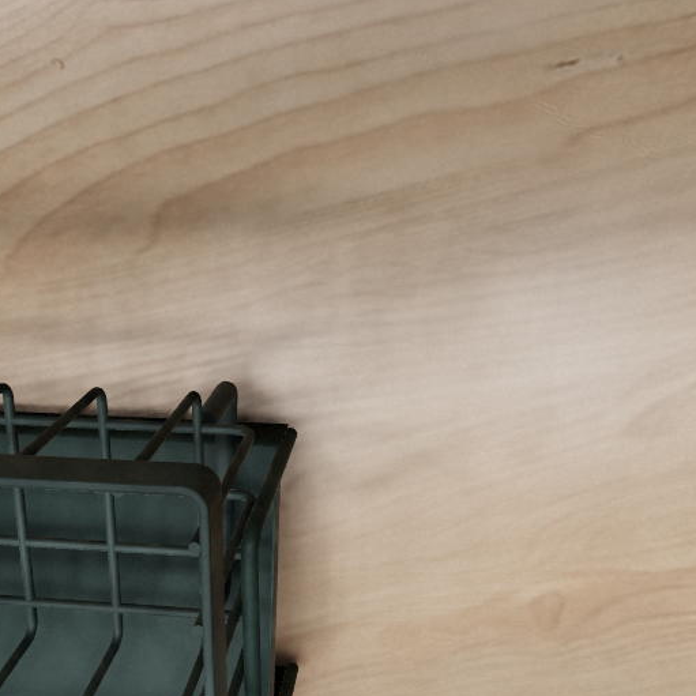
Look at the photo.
- Of the spot at (x=15, y=495) and the spot at (x=296, y=651), which sits deeper in the scene?
- the spot at (x=296, y=651)
- In three-dimensional space, how far apart are the spot at (x=15, y=495) and the spot at (x=436, y=105)? No need to be exact.
- 17 centimetres
- How far apart are the spot at (x=497, y=176) and the spot at (x=63, y=51) in real space, point to point? No need to be exact.
- 13 centimetres
- From the spot at (x=296, y=651), how far is the spot at (x=657, y=469)? No need to be exact.
- 14 centimetres
- What's the range from the camera to the spot at (x=6, y=7)? No need to be exact.
- 21 centimetres
